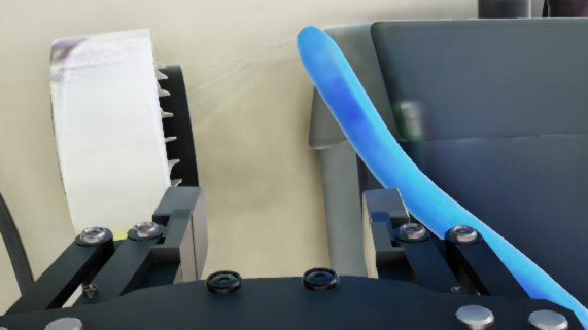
Q: what in-plane offset gets the end effector aligned with the surface at column 581, row 20 in the wrist cam view
A: 81 millimetres right and 41 millimetres up should do it.
Q: Am I to the right of the surface at column 258, row 191, meaning I should slide left?
A: yes
Q: Are the gripper fingertips closer than 32 millimetres to the surface at column 444, row 190?
A: no
